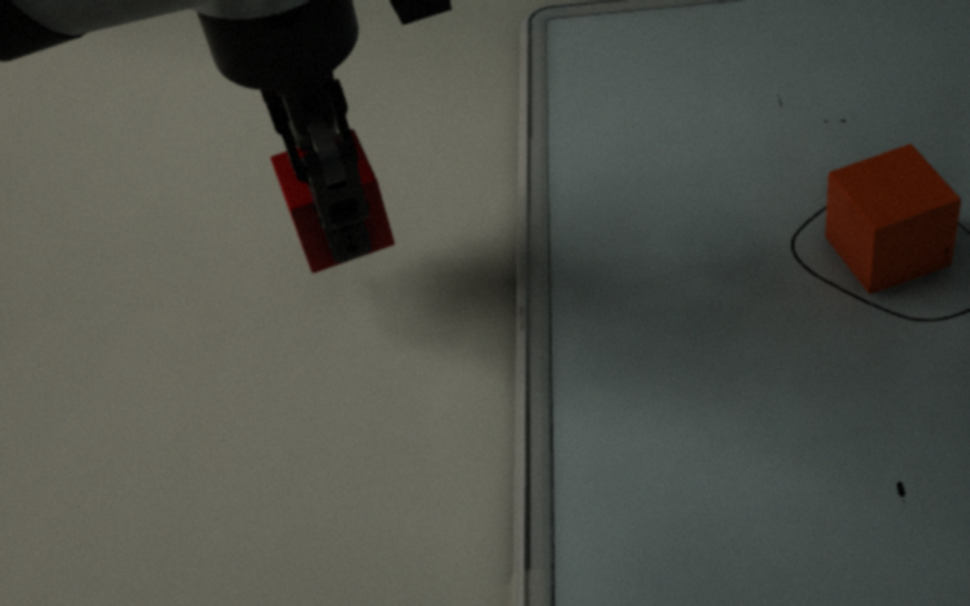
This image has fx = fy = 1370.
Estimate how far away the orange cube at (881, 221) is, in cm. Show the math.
Physical size ~ 7.7 cm
Edges: (828, 240), (957, 195)
Size in pixels = sqrt((957 - 828)**2 + (240 - 195)**2) = 137 px
Distance from the camera = focal length * physical size / size in pixels = 1370 * 7.7 / 137 = 77.0 cm
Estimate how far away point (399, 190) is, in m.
0.87
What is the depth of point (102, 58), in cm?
101.5
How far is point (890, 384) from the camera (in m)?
0.69
